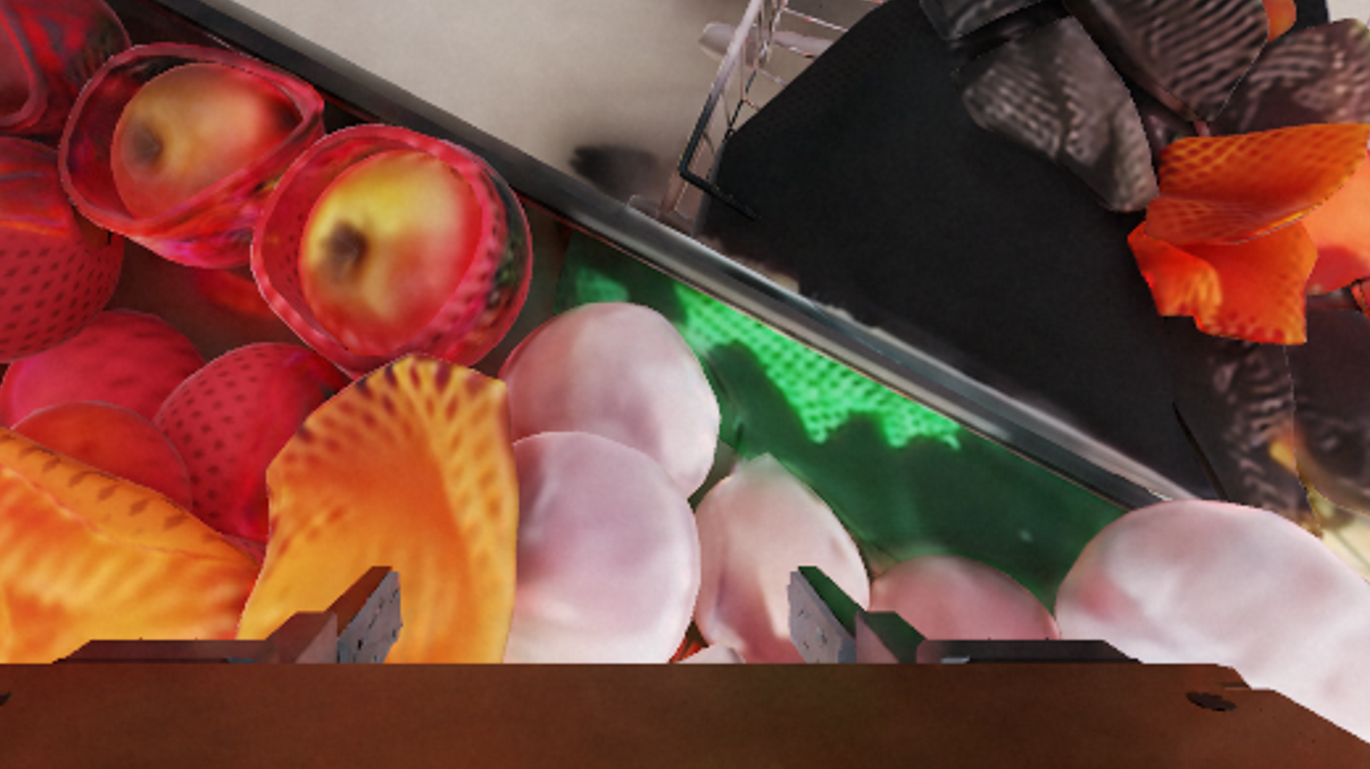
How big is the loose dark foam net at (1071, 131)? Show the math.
Real size ≈ 13.1 cm
Edges: (1004, 42), (1130, 210)
Size in pixels = √((1130 - 1004)² + (210 - 42)²) = 210 px
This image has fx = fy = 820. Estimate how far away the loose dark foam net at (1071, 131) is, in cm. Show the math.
Depth = focal length · real size / size in pixels = 820 · 13.1 / 210 = 51.2 cm
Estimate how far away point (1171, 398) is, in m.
0.491
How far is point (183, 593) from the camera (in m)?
0.208
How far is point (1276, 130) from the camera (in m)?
0.490
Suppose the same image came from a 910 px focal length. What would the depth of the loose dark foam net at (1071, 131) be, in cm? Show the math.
Depth = focal length · real size / size in pixels = 910 · 13.1 / 210 = 56.8 cm
